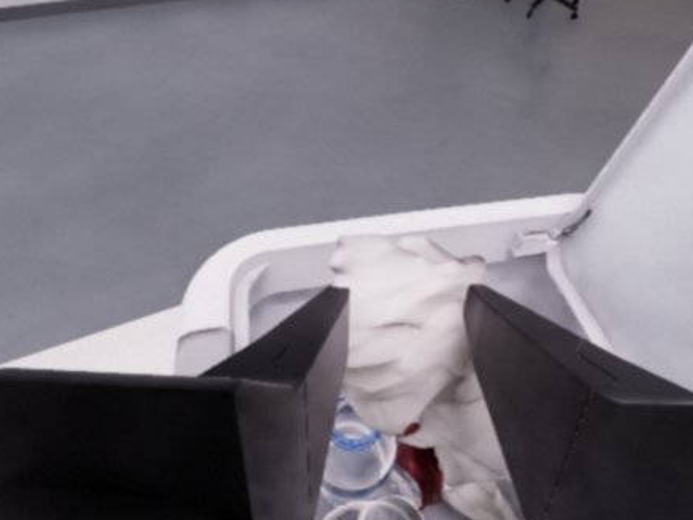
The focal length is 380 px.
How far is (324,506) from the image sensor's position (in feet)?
1.335

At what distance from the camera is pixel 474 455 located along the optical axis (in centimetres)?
11.8

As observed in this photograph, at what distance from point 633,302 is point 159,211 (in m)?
1.855

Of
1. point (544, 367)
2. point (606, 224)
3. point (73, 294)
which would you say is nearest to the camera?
point (544, 367)

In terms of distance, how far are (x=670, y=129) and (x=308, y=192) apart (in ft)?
5.664

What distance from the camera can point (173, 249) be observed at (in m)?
1.600

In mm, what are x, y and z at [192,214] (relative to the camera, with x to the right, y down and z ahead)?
(-692, -204, 1728)

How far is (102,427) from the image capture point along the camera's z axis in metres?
0.035

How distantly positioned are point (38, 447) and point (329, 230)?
6.53 inches

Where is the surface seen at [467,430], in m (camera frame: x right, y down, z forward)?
(0.037, 0.052, 0.117)

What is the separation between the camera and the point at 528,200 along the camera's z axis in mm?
215

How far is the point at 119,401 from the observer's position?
0.034m

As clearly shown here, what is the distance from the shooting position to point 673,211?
16.0 centimetres

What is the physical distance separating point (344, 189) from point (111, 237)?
104.3cm

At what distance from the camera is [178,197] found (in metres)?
1.798

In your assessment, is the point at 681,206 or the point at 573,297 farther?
the point at 573,297

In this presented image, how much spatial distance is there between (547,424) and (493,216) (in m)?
0.157

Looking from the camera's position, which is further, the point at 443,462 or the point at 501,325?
the point at 443,462

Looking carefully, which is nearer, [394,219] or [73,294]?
[394,219]

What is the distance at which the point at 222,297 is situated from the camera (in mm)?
172

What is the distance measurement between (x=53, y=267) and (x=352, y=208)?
49.28 inches

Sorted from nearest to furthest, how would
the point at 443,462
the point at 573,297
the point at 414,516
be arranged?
the point at 443,462 < the point at 573,297 < the point at 414,516

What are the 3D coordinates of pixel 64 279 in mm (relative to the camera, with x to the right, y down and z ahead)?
(-1100, 77, 1495)
